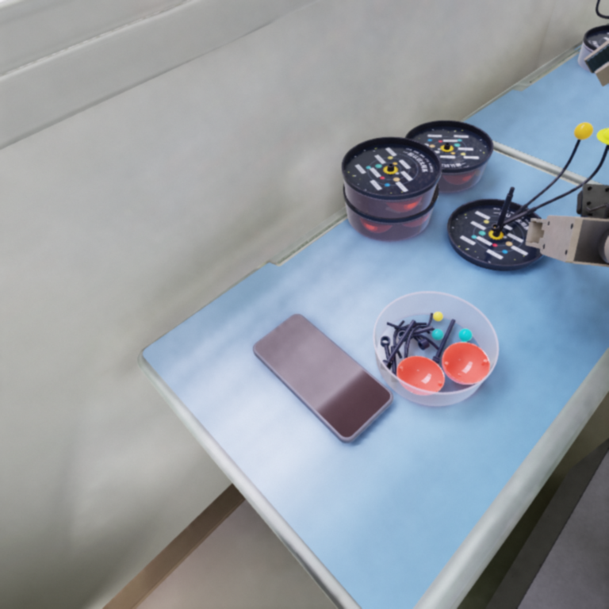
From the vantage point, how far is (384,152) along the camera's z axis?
0.601 meters

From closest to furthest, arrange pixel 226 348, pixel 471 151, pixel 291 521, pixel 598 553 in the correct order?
pixel 291 521
pixel 226 348
pixel 471 151
pixel 598 553

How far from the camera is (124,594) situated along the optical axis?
3.283 feet

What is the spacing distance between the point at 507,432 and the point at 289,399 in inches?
8.60

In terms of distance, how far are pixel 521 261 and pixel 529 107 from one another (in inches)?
15.07

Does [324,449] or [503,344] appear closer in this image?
[324,449]

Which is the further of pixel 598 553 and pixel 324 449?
pixel 598 553

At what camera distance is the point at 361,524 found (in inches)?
15.35

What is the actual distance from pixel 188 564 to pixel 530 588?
738mm

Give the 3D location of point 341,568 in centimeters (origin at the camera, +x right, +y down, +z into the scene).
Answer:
(3.1, 22.2, 37.0)

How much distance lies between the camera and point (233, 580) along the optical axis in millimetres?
1016

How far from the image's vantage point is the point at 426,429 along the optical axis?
0.437 m

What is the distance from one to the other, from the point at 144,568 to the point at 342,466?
866 mm

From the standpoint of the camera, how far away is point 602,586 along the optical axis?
0.707 meters

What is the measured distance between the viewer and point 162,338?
1.743 feet

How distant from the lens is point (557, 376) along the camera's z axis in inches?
18.13

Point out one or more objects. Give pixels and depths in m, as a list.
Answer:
- closed translucent case (377, 229): 0.583 m
- phone (299, 345): 0.498 m
- round black container (461, 185): 0.638 m
- red hemisphere shell (463, 365): 0.471 m

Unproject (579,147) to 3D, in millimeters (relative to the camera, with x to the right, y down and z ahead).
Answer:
(430, -245, 691)
